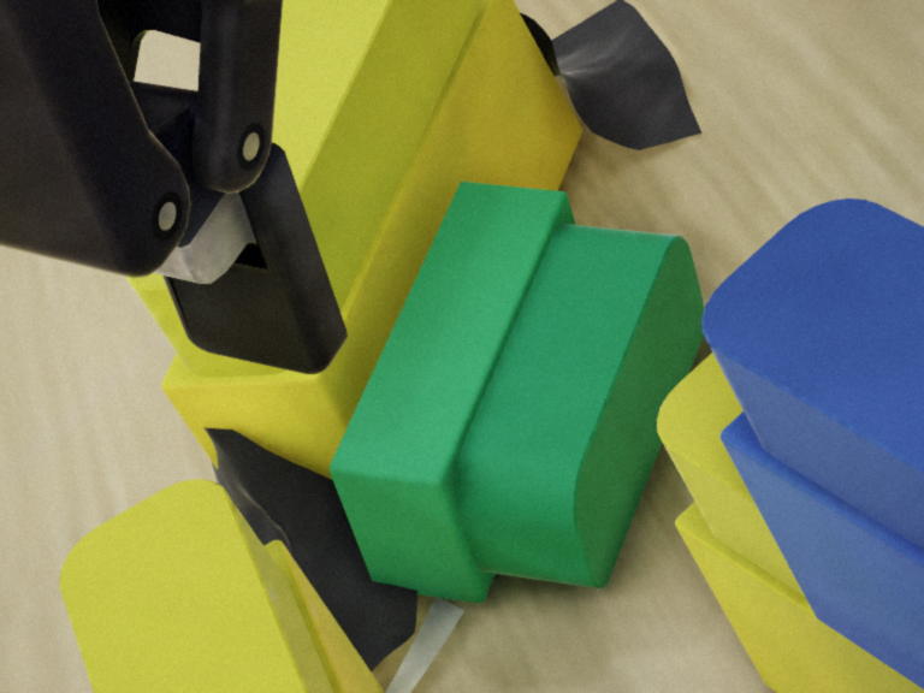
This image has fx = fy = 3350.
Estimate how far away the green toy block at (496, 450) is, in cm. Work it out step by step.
True span ≈ 6.4 cm
Endpoints: (440, 597), (584, 226)
Span in the image = √((584 - 440)² + (597 - 226)²) = 398 px
Distance = focal length × true span / span in the image = 3350 × 6.4 / 398 = 53.9 cm
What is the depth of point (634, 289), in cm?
53.1
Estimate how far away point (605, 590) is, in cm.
52.5
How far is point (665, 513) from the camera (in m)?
0.53
